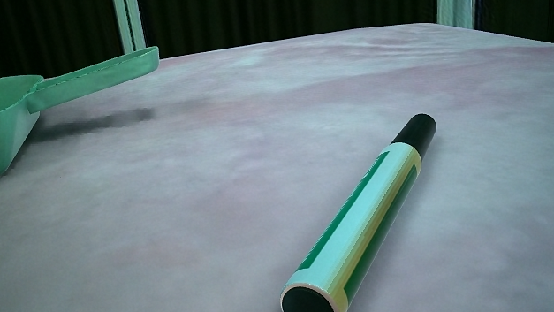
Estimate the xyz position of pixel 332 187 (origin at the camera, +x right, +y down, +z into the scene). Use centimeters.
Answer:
(2.3, 1.3, 20.5)

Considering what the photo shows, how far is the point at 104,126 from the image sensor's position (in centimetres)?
32.0

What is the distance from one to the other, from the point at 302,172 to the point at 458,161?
0.07 meters

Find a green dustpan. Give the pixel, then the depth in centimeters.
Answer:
[19,106], 26.6 centimeters

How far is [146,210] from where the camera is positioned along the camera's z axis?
20.4cm

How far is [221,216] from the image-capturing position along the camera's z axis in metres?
0.19

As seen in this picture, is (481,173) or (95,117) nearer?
(481,173)

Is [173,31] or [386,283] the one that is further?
[173,31]

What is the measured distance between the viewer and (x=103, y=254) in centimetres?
17.5

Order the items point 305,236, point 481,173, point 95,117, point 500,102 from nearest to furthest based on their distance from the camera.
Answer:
1. point 305,236
2. point 481,173
3. point 500,102
4. point 95,117

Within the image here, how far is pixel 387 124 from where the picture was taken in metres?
0.27

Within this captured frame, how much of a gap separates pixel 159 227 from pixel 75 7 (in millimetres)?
700

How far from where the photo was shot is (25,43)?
760 millimetres

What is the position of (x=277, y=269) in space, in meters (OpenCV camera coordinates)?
(0.000, 0.035, 0.157)

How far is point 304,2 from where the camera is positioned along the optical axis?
0.73 metres

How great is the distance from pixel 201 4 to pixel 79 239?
2.031 feet

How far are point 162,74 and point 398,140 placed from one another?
0.28m

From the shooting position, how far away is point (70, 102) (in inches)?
15.04
